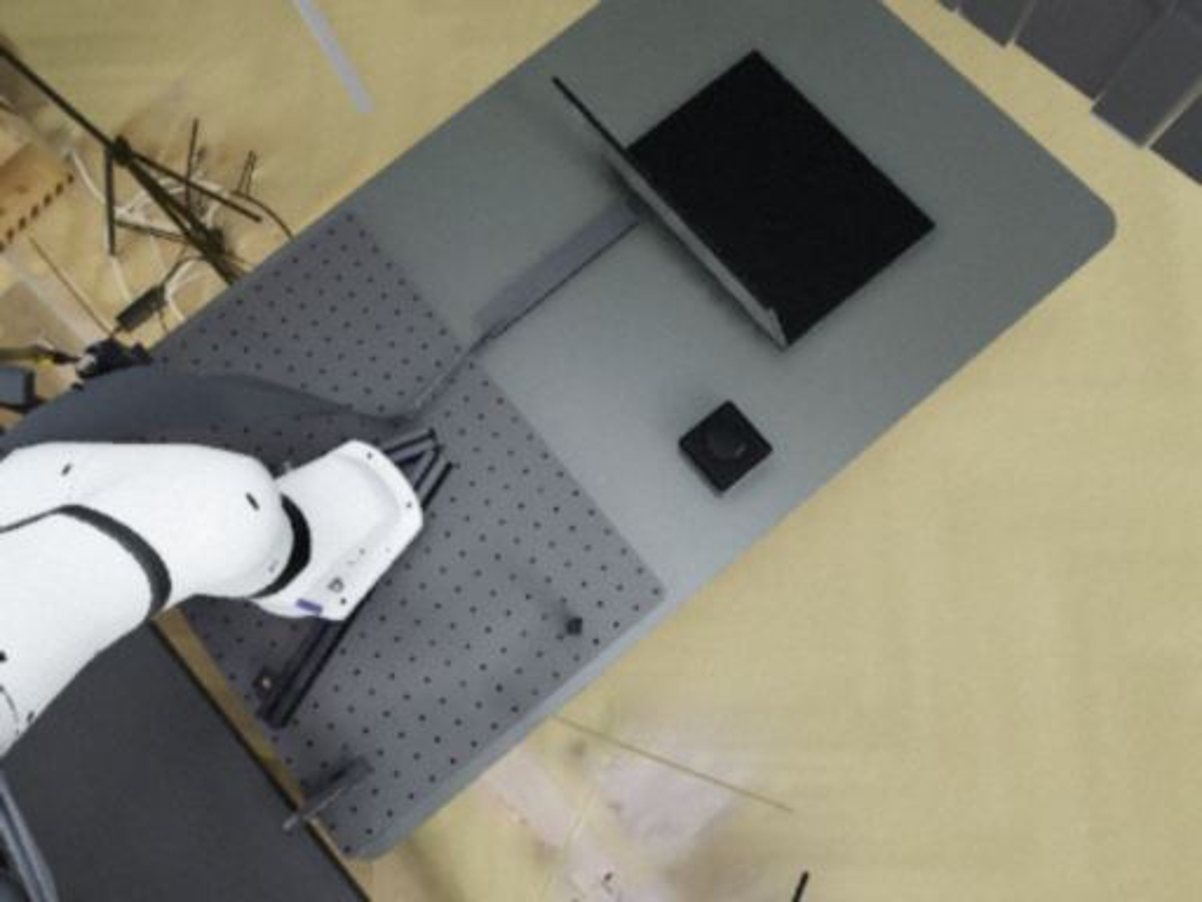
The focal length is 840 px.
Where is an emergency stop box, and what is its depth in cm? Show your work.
Pixel: (738, 449)
Edges: (695, 474), (752, 425)
Size in pixels = sqrt((752 - 695)^2 + (474 - 425)^2) = 75 px
True size: about 8.7 cm
Distance = focal length * true size / size in pixels = 840 * 8.7 / 75 = 97.4 cm
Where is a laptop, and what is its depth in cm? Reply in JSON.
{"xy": [757, 233], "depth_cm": 106.0}
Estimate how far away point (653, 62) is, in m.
1.144
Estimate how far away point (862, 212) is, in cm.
105.5
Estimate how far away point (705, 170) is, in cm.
108.4
